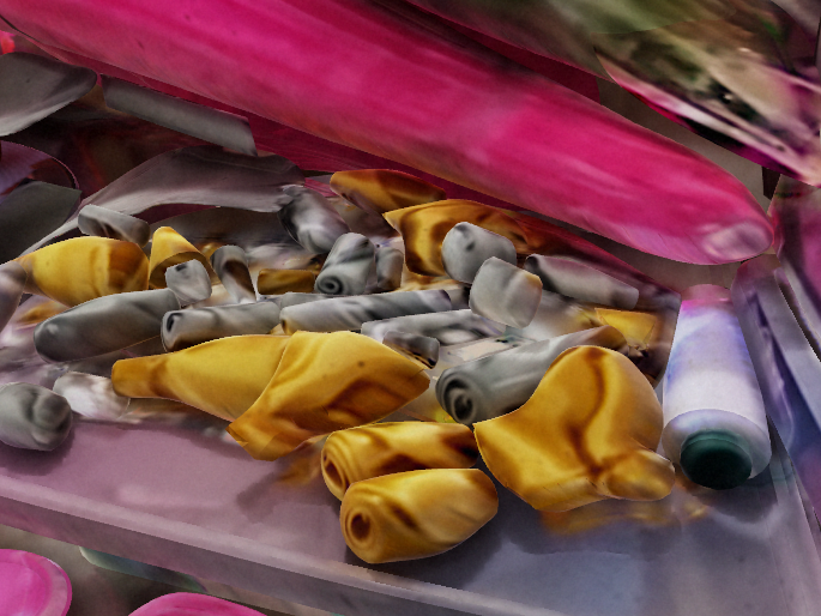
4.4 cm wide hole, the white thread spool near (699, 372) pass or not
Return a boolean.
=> True
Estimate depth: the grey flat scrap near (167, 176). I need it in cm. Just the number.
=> 23
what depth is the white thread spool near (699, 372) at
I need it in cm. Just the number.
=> 17
